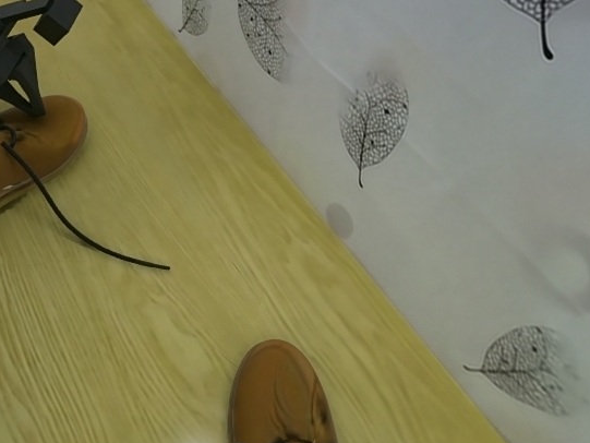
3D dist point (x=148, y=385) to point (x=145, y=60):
46 cm
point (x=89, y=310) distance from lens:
51 cm
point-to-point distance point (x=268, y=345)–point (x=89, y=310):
17 cm
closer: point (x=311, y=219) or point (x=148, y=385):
point (x=148, y=385)
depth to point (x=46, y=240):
54 cm
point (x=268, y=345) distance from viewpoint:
51 cm
